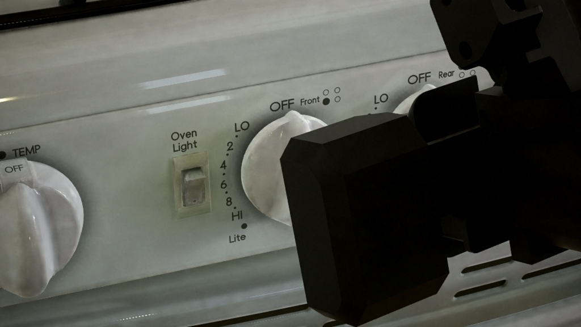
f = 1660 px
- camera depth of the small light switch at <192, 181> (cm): 76.3
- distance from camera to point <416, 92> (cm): 79.8
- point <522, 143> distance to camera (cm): 53.8
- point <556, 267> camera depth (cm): 92.1
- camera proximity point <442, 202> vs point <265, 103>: point <442, 202>
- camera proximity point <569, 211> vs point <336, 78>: point <569, 211>
